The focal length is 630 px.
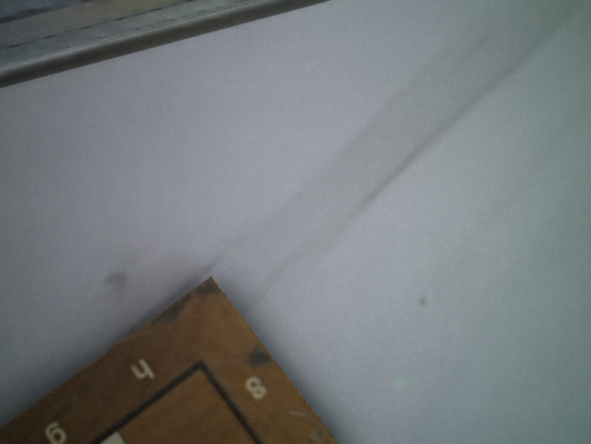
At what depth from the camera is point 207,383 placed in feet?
0.538

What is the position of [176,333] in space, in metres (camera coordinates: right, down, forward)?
(-0.031, 0.030, 0.168)

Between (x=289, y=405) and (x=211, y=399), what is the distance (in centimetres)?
2.0

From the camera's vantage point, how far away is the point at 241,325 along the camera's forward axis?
6.68 inches

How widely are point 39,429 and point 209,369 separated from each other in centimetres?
4.4

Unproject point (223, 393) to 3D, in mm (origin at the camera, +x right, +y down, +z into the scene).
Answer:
(-19, 44, 163)

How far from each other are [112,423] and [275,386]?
0.042m

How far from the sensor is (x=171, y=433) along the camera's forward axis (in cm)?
16.0

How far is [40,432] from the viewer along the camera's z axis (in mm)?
158

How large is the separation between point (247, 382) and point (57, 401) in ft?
0.159

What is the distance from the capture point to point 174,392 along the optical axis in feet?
0.535

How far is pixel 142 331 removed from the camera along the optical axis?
16.8 centimetres

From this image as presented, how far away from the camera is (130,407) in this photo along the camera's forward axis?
0.529 ft

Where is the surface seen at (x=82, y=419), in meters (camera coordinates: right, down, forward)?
(-0.054, 0.050, 0.160)

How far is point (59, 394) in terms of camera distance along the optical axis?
0.530 ft

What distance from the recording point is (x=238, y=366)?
6.53 inches

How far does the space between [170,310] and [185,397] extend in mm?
23
